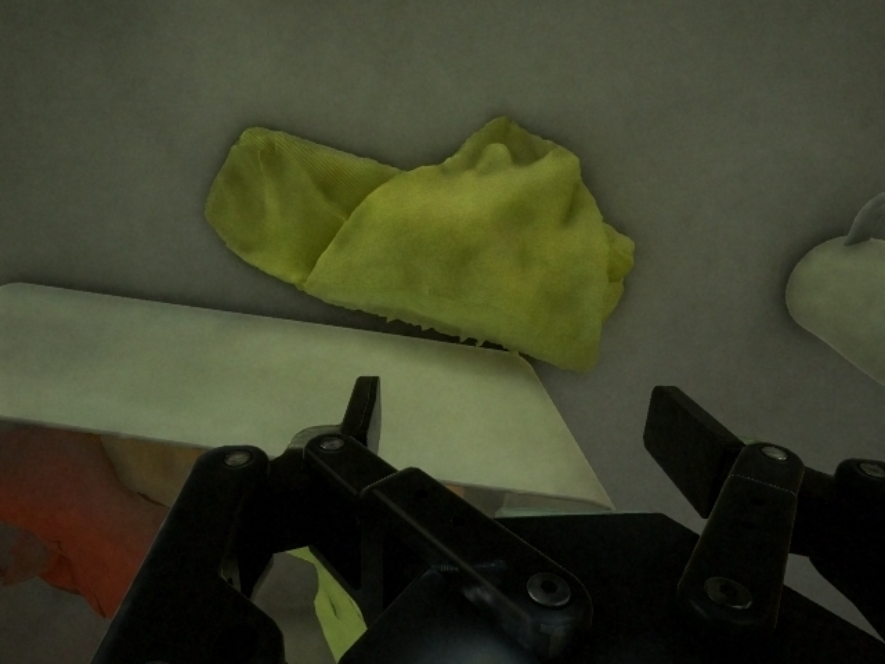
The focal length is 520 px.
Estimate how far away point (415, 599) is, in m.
0.076
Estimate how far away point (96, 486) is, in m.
0.308
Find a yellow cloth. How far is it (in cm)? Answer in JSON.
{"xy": [556, 259], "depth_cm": 28.4}
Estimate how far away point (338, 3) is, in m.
0.279
